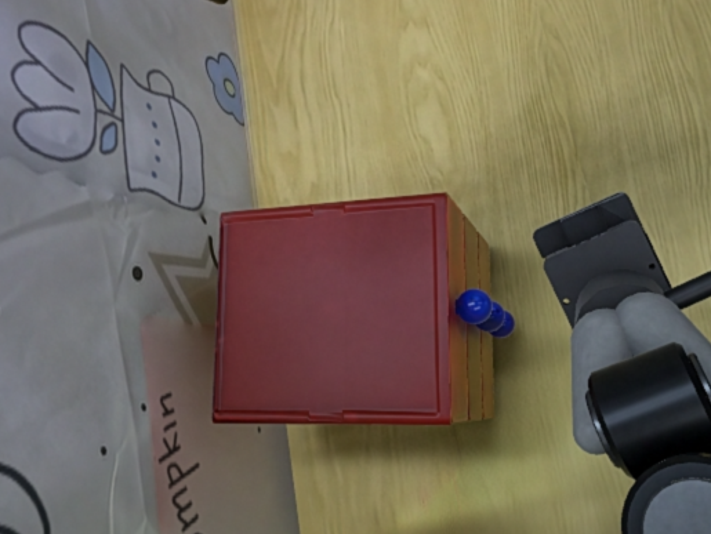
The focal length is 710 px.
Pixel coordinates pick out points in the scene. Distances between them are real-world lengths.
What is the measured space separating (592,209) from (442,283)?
0.492ft

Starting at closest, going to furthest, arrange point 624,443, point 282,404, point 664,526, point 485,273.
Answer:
point 664,526
point 624,443
point 282,404
point 485,273

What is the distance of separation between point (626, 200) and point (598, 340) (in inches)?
4.46

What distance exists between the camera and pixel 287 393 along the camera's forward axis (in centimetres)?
60.1

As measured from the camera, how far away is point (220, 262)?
64.2cm

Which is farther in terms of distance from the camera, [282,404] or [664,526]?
[282,404]

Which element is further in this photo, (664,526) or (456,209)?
(456,209)

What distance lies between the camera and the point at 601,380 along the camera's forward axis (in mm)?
350

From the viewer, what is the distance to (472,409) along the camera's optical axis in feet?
2.09

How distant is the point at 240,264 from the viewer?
638 mm

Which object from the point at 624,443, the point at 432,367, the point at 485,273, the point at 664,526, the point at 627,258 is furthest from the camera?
the point at 485,273

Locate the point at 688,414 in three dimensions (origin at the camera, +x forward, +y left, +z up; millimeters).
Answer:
(321, -154, -69)

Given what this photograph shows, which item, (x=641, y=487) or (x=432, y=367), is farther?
(x=432, y=367)

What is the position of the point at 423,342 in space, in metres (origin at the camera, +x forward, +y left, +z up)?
(0.568, -0.055, -0.061)

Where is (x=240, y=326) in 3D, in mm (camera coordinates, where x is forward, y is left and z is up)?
(627, 100, -52)

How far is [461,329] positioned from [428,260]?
0.245ft

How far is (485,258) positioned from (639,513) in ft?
1.54

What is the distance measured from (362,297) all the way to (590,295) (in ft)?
0.74

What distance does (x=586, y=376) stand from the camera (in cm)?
37.2

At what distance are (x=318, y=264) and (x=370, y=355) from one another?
0.304 ft

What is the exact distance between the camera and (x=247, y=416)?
60.7 cm

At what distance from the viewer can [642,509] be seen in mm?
299

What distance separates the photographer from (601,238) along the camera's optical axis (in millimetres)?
438
